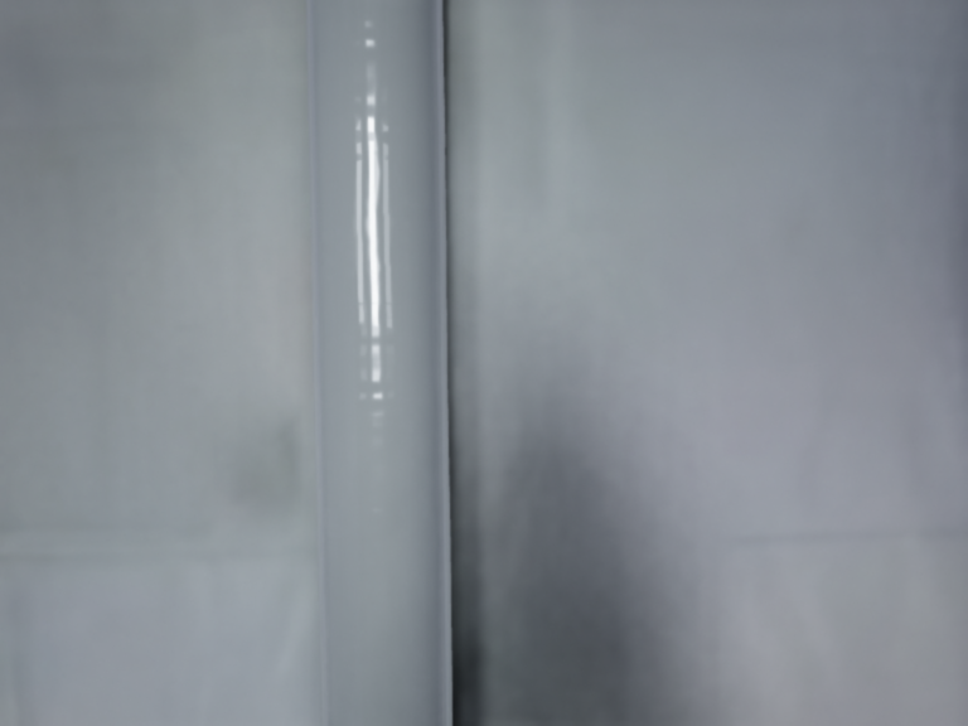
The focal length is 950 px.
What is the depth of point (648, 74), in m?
0.358
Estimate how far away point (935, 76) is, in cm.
35.4
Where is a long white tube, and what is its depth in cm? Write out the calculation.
Location: (371, 627)
Endpoints: (312, 364), (447, 361)
Size in pixels = √((447 - 312)² + (364 - 361)²) = 135 px
True size ≈ 4.7 cm
Distance = focal length × true size / size in pixels = 950 × 4.7 / 135 = 33.1 cm
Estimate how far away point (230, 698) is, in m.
0.376
